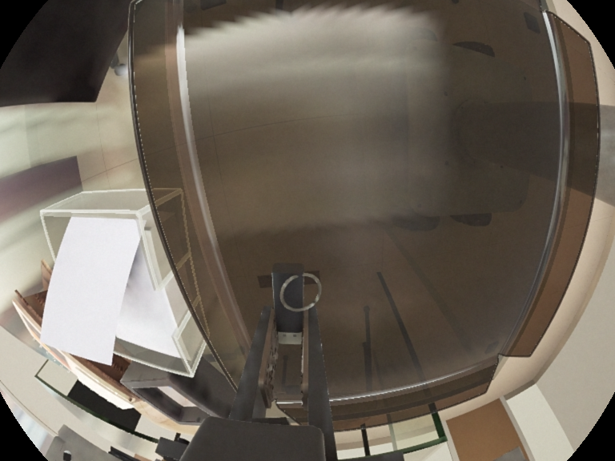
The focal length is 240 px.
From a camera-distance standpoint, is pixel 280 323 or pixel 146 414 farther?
pixel 146 414

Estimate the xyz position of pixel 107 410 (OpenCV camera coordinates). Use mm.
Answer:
(-1006, 909, 648)

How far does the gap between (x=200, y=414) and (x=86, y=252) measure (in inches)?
6.93

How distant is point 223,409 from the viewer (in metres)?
0.147

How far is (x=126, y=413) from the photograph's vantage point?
2.524 feet

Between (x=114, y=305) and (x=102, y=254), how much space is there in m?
0.025

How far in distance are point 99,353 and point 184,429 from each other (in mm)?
1191

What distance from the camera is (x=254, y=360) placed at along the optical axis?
0.276ft

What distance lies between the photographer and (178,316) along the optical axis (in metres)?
0.115

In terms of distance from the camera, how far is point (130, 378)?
5.24 inches

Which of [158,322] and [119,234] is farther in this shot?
[158,322]

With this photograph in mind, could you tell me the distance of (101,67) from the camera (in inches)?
2.96

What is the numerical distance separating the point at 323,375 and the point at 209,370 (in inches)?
5.22

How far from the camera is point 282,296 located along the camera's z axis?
9.8 cm

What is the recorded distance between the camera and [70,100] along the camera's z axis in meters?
0.068

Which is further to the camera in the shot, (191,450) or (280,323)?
(280,323)

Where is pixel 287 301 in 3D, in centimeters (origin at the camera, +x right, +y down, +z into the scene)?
(-0.9, 3.2, 10.3)
